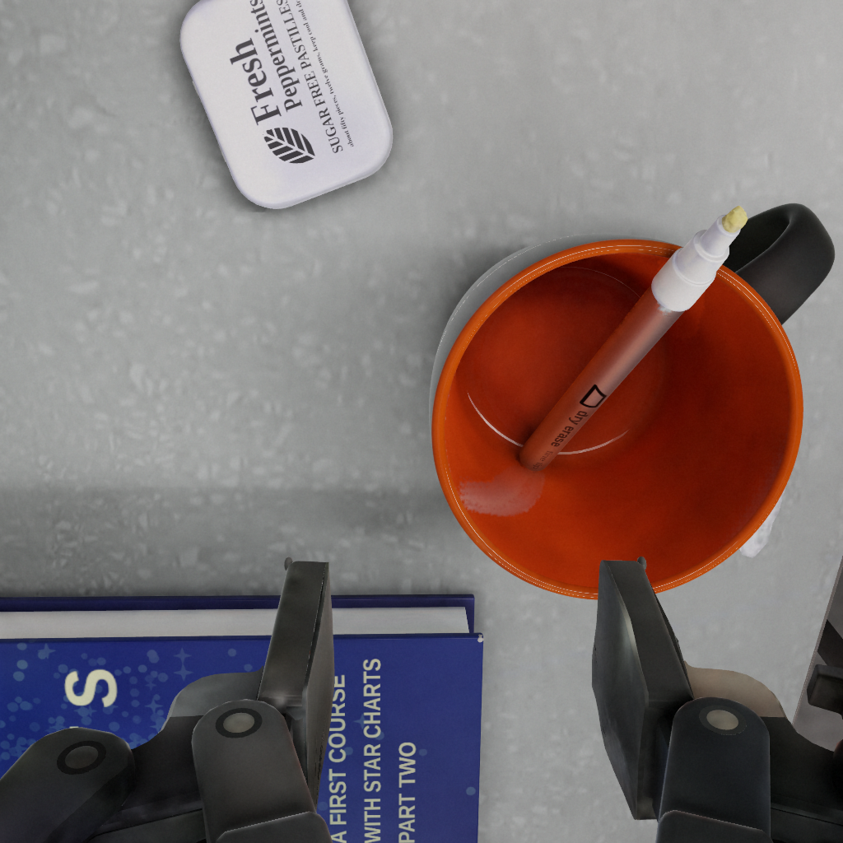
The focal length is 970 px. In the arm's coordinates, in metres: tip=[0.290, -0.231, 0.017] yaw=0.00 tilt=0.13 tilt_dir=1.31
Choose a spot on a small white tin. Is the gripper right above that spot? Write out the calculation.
Small white tin: pixel (315, 98)
Spot straight below the gripper: (442, 490)
Offset right in the image ≈ -0.033 m
Offset up in the image ≈ 0.093 m
Image right, in the arm's axes = (cos(yaw), sin(yaw)) = (cos(0.00), sin(0.00)) = (1.000, 0.000)
Image up, in the arm's axes = (-sin(yaw), cos(yaw)) = (0.000, 1.000)
Move = offset right × image right + offset up × image up = -0.033 × (1.000, 0.000) + 0.093 × (0.000, 1.000) = (-0.033, 0.093) m
Target = tip + move = (0.290, -0.231) + (-0.033, 0.093) = (0.257, -0.138) m
Distance to move = √((-0.033)² + 0.093²) = 0.099 m
Lined up (within 0.02 m)? 0.099 ≥ 0.02, so no
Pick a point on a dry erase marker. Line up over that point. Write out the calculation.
Dry erase marker: pixel (668, 307)
Spot straight below the gripper: (442, 490)
Offset right in the image ≈ 0.050 m
Offset up in the image ≈ 0.045 m
Image right, in the arm's axes = (cos(yaw), sin(yaw)) = (cos(0.00), sin(0.00)) = (1.000, 0.000)
Image up, in the arm's axes = (-sin(yaw), cos(yaw)) = (0.000, 1.000)
Move = offset right × image right + offset up × image up = 0.050 × (1.000, 0.000) + 0.045 × (0.000, 1.000) = (0.050, 0.045) m
Target = tip + move = (0.290, -0.231) + (0.050, 0.045) = (0.340, -0.186) m
Distance to move = √(0.050² + 0.045²) = 0.067 m
Lined up before the move (within 0.02 m)? 0.067 ≥ 0.02, so no
